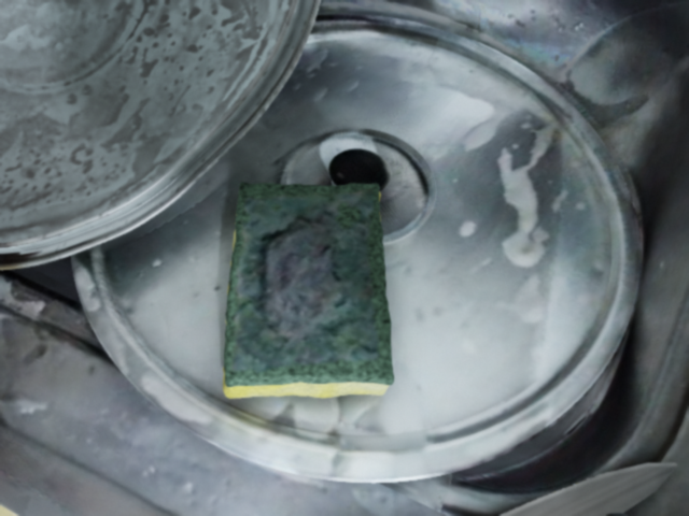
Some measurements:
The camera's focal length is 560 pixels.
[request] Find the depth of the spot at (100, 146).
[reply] I'd say 11.4 in.
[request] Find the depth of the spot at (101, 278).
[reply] I'd say 11.0 in.
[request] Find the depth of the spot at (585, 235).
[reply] I'd say 12.2 in.
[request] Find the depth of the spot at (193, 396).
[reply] I'd say 9.9 in.
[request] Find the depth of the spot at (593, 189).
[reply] I'd say 12.9 in.
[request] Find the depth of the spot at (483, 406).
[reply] I'd say 10.1 in.
